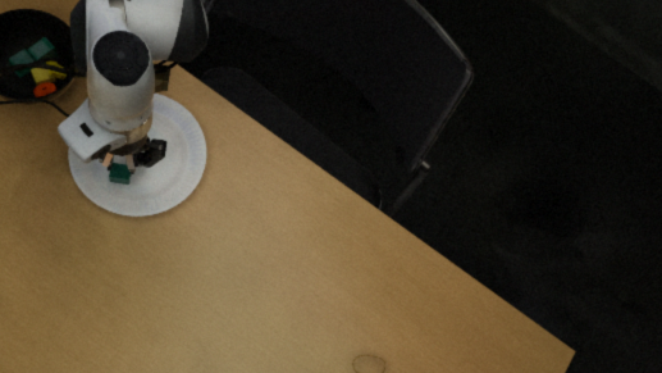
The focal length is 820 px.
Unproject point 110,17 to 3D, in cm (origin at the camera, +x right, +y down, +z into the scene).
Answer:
(-28.7, -22.0, 106.5)

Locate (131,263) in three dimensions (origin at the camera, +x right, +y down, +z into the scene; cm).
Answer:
(-32.2, 12.4, 132.0)

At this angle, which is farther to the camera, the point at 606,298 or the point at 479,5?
the point at 479,5

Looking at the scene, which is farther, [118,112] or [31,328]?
[31,328]

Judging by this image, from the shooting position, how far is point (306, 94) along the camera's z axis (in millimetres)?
2677

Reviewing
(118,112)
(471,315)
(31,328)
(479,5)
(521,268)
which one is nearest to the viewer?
(118,112)

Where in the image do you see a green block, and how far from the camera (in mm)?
(41, 45), 1377 mm

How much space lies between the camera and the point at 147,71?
1.039 m

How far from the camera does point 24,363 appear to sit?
122.8 centimetres

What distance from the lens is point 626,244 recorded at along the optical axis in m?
2.736

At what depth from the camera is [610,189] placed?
9.204ft

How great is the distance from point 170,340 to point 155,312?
5.2 cm

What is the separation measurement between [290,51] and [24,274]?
1598 millimetres

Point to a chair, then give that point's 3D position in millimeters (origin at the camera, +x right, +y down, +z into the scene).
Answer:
[401, 64], at (131, -227, 1522)

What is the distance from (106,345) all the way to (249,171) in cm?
37.7

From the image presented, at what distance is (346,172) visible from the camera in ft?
5.624

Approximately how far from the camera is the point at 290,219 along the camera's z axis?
141.1 cm

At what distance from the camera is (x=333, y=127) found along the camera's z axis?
104.42 inches

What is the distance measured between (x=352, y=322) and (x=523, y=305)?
1.333m
